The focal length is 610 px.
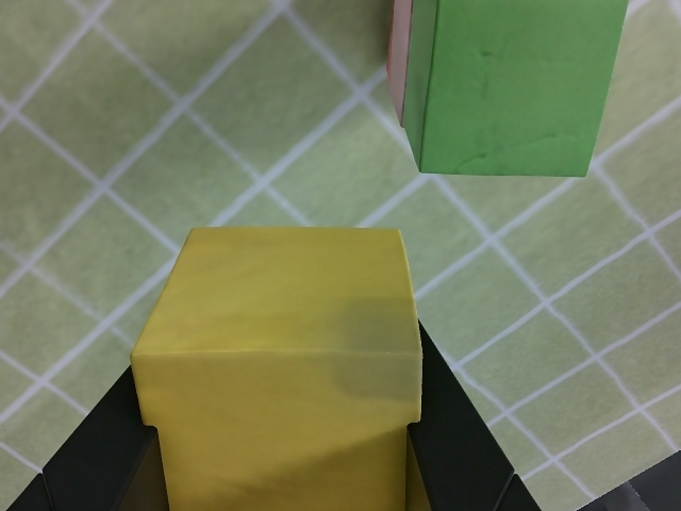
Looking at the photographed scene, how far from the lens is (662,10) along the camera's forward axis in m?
0.20

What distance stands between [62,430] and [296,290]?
25.2 centimetres

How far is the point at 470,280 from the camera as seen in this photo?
9.81 inches

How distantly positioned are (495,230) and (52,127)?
0.17m

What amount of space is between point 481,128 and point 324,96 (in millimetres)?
108

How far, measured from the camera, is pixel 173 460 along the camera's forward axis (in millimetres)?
78

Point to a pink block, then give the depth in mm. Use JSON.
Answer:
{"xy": [401, 66], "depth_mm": 152}

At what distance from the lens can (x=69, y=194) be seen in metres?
0.23

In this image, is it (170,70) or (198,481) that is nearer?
(198,481)

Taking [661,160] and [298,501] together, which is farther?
[661,160]

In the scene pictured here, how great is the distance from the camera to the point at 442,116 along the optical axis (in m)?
0.11

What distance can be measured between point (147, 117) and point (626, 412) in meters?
0.24

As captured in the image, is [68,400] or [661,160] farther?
[68,400]

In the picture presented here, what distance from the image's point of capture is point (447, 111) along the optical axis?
0.374 ft

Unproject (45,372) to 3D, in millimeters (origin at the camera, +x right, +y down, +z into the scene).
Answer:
(-131, 52, 270)

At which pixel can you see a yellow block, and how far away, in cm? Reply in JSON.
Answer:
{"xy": [316, 386], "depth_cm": 7.3}

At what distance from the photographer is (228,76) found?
0.21 metres

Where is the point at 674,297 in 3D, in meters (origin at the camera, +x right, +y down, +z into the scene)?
(0.139, 0.017, 0.254)

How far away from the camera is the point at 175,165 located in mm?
225
